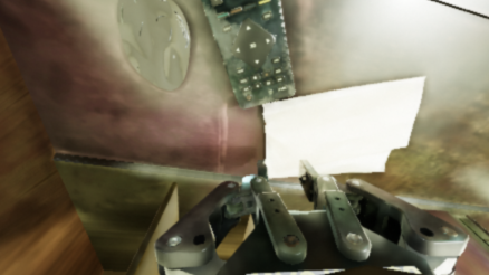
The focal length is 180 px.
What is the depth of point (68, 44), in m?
0.160
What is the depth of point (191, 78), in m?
0.180
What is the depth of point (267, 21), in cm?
13.9
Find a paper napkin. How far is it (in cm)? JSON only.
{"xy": [383, 120], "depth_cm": 21.1}
